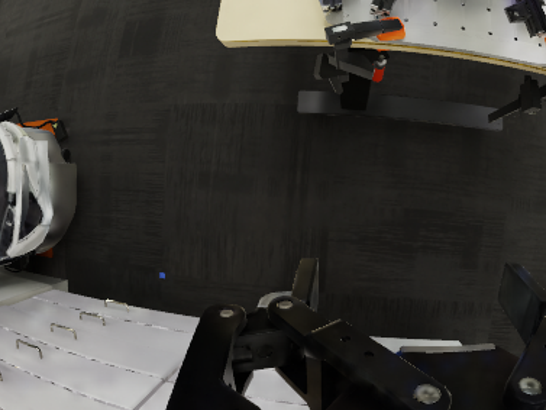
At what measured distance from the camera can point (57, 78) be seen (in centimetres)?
141.1

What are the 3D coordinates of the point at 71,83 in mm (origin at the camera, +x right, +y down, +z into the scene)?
(-906, -539, 1389)

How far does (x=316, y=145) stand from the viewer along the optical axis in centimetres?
117.0

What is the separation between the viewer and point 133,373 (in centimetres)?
73.6

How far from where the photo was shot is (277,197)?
120.2 cm

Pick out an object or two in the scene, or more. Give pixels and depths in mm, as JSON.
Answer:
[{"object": "counter drawer", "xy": [57, 332], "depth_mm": 892}]

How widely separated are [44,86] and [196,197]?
997 mm

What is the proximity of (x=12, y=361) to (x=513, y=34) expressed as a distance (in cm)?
119.7

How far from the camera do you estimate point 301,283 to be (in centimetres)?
13.1

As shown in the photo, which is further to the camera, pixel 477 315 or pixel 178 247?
pixel 178 247

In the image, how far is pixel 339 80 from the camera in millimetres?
604

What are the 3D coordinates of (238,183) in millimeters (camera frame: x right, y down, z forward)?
(-119, -74, 1230)

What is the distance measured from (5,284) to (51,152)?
0.576m

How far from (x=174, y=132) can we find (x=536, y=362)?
132.0 centimetres

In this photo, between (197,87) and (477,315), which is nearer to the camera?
(477,315)

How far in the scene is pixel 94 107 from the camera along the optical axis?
53.50 inches

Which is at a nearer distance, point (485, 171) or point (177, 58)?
point (485, 171)

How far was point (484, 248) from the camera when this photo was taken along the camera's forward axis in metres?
1.056
